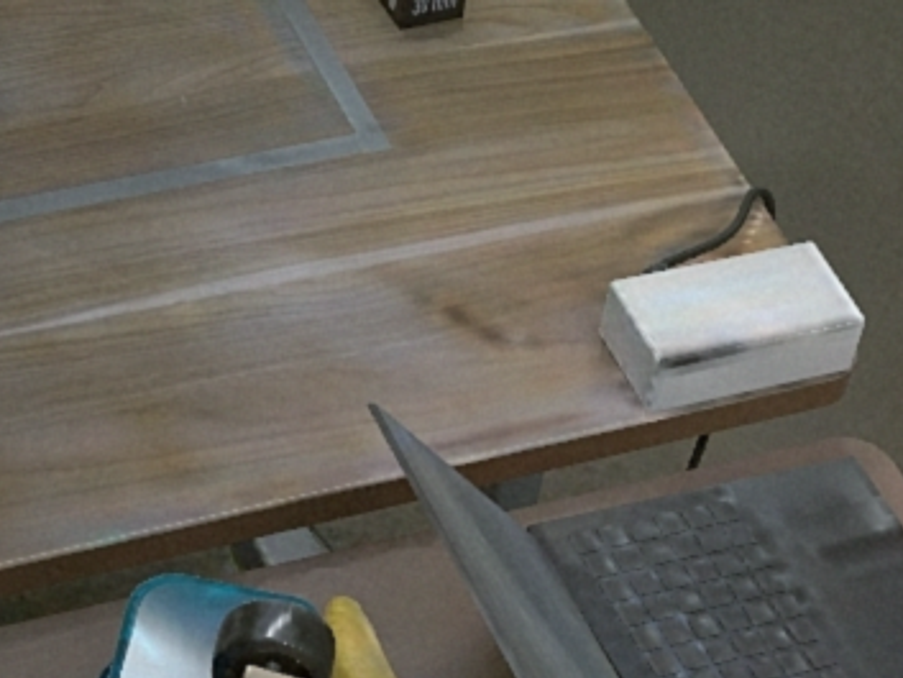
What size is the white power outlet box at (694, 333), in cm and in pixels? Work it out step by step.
True size ≈ 14.9 cm
Opposite edges: (609, 352), (851, 298)
Size in pixels = √((851 - 609)² + (352 - 298)²) = 248 px
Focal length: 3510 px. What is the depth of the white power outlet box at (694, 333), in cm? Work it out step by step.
Distance from the camera = focal length × true size / size in pixels = 3510 × 14.9 / 248 = 210.9 cm
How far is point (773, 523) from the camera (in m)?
2.050
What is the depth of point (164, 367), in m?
2.010
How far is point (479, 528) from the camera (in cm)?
187.1
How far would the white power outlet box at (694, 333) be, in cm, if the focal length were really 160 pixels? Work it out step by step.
Distance from the camera = focal length × true size / size in pixels = 160 × 14.9 / 248 = 9.6 cm
